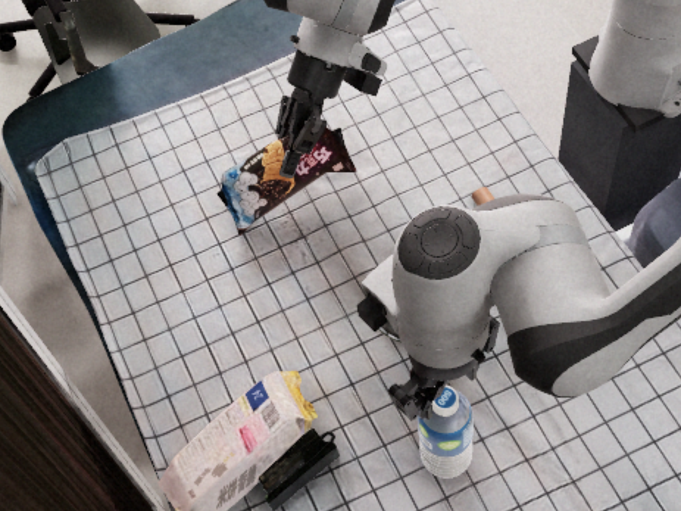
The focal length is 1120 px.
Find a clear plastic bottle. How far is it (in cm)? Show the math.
Position in the image: (446, 451)
Edge pixels: (419, 434), (473, 434)
Apparent size = 473 − 419 = 54 px
Real size ≈ 6.3 cm
Depth = focal length × real size ÷ apparent size = 1120 × 6.3 ÷ 54 = 130.7 cm
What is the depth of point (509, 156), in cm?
163.4
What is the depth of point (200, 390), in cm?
152.1
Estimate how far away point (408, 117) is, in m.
1.697
